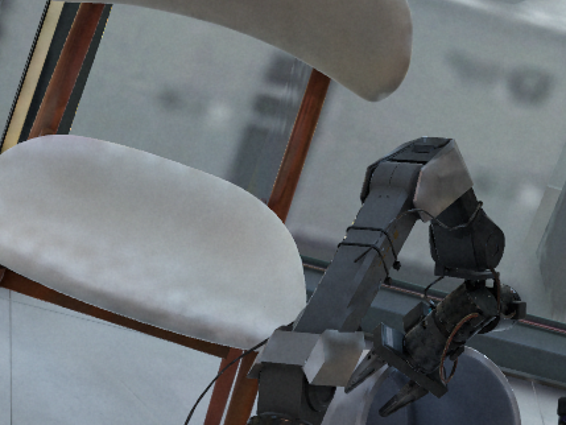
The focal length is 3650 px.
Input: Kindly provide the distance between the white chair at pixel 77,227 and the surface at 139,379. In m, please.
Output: 0.7
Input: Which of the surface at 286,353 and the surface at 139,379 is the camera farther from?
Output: surface at 139,379
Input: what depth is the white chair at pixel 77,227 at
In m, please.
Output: 4.3
